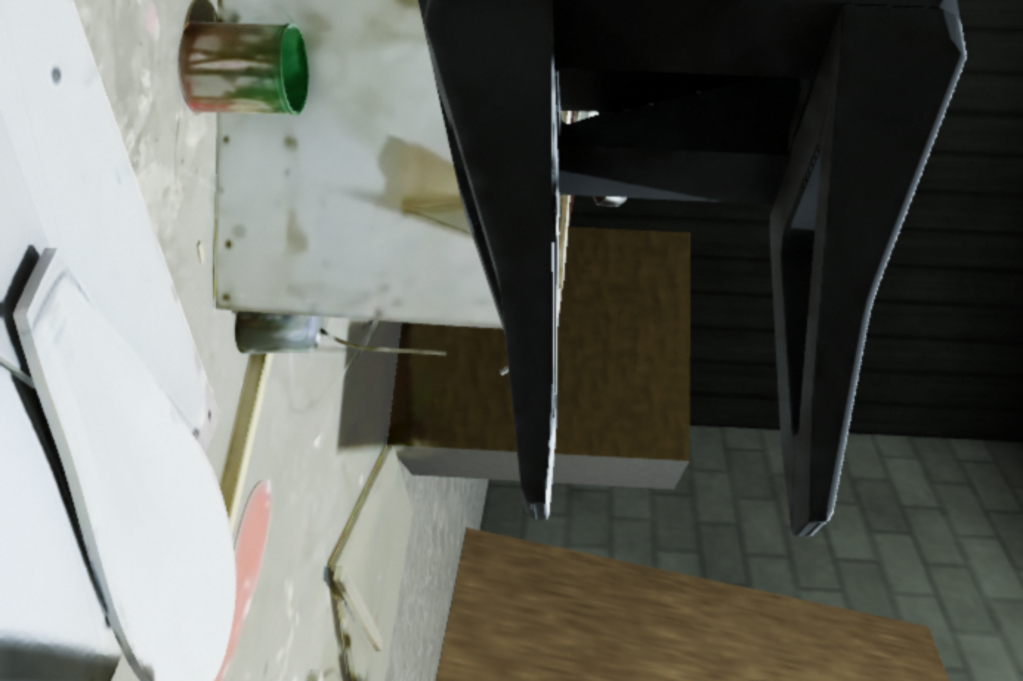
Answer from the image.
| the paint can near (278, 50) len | 14.7 cm |
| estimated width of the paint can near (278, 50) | 9.8 cm |
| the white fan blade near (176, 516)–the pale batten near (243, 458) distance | 104.6 cm |
